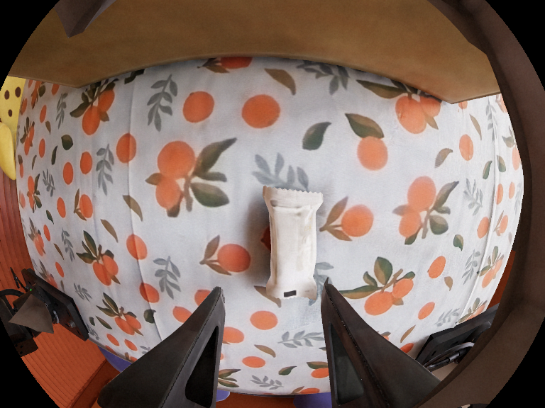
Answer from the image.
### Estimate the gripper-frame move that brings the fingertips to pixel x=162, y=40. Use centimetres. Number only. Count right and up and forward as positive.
(-5.7, 12.7, 3.7)

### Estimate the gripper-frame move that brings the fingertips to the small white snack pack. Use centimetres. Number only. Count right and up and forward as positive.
(1.4, 2.5, 2.5)

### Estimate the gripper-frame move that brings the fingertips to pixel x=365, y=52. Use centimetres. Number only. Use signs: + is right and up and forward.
(4.7, 11.9, 4.1)

